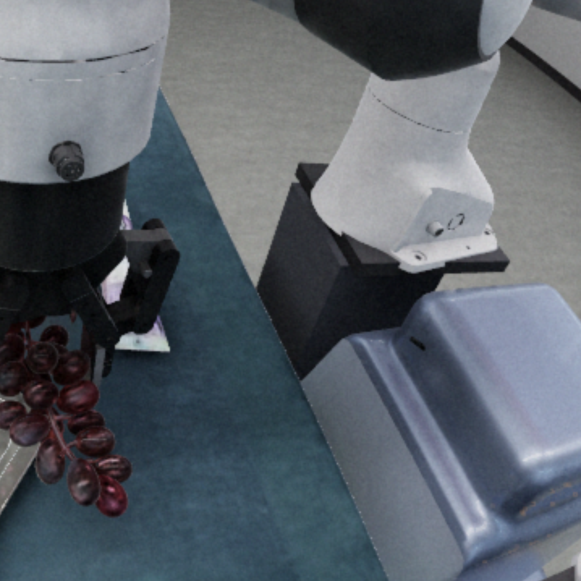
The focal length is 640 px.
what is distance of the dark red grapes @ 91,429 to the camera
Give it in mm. 319 millimeters
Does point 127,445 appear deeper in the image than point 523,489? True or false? false
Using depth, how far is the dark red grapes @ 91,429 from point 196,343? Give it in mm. 185 millimeters
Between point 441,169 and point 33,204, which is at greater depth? point 441,169
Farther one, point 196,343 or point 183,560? point 196,343
